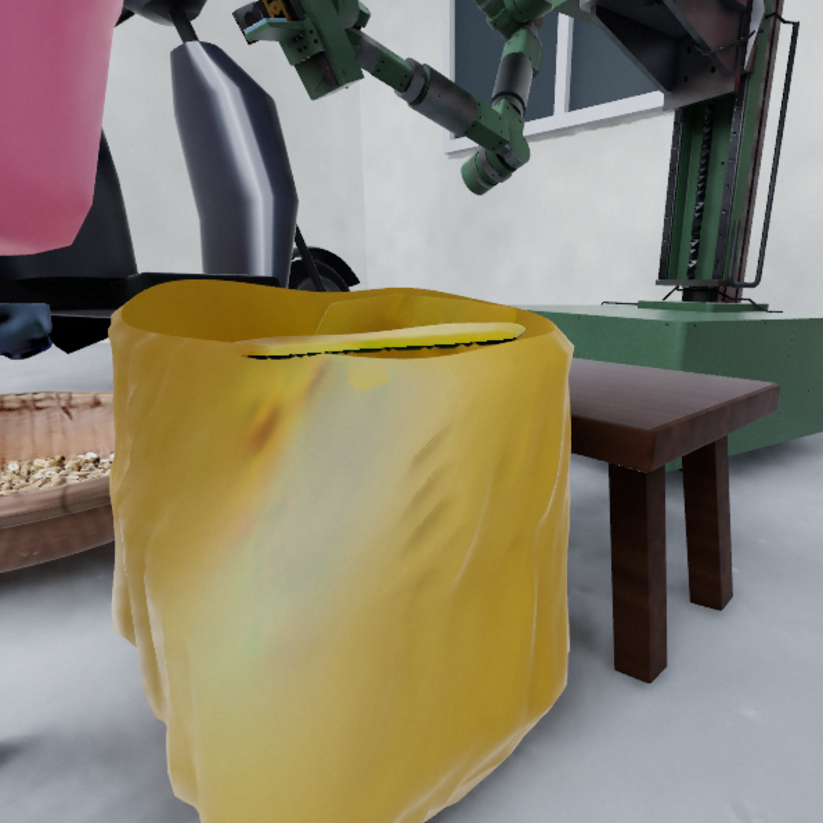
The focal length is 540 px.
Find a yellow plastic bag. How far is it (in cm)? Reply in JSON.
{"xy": [400, 555], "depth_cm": 19.6}
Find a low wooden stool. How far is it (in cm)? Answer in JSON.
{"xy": [639, 446], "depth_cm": 30.0}
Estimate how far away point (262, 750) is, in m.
0.189
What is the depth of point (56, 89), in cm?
16.5
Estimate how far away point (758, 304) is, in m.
1.022
